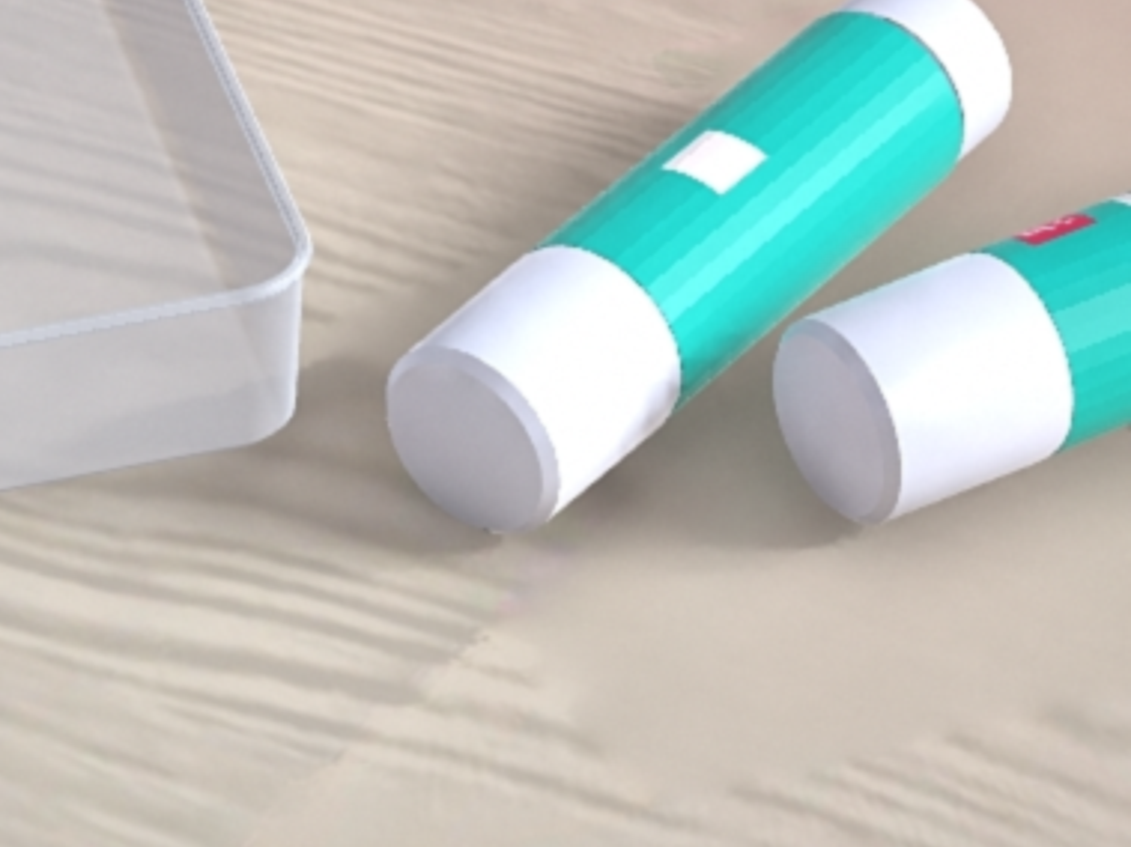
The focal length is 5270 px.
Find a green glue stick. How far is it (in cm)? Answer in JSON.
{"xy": [1045, 308], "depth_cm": 59.6}
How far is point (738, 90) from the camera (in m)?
0.63
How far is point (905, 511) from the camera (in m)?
0.60
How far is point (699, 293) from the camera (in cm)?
60.6
